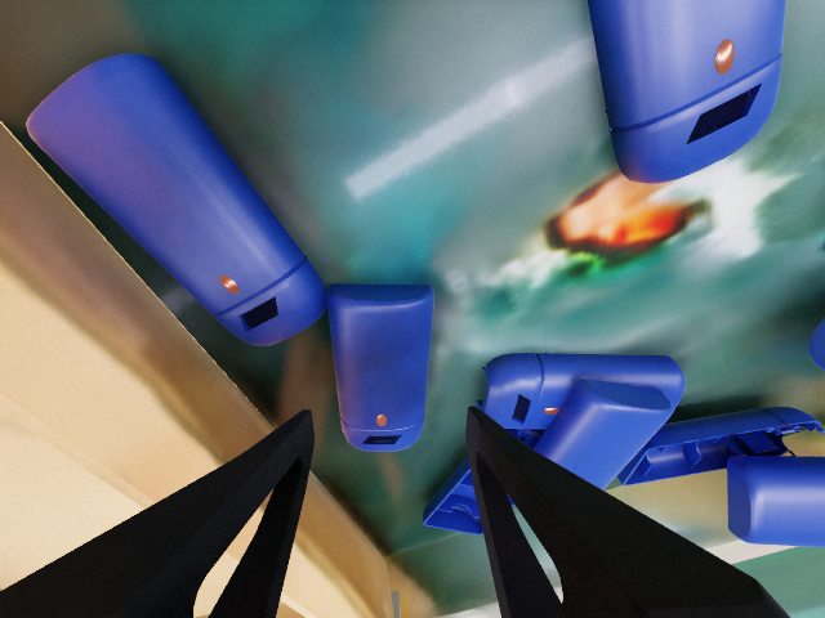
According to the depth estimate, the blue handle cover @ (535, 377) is 0.14 meters from the camera.
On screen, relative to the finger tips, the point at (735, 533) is lower.
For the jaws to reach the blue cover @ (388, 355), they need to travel 0.00 meters left, 0.01 meters up and 0.02 meters forward.
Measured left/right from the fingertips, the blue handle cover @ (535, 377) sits 0.06 meters right.
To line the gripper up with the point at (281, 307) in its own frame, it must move 0.04 meters up.
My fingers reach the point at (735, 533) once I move 0.18 meters right, 0.09 meters down and 0.01 meters forward.
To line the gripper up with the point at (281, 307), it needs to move 0.04 meters left.
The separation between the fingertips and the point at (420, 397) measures 0.03 meters.
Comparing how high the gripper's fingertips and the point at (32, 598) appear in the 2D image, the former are higher.
